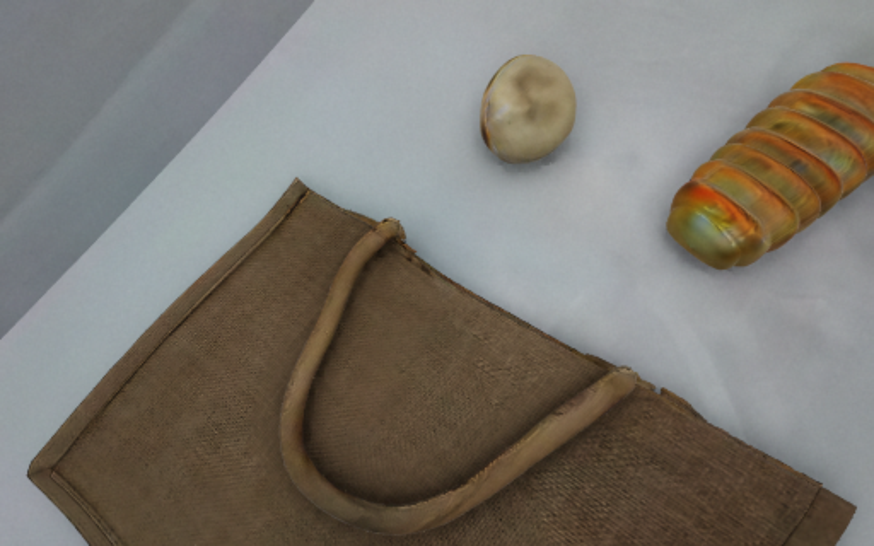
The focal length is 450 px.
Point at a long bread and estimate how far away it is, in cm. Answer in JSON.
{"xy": [757, 185], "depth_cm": 24.1}
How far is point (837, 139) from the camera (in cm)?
24.1
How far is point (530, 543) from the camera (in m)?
0.233
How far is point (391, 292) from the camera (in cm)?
29.9
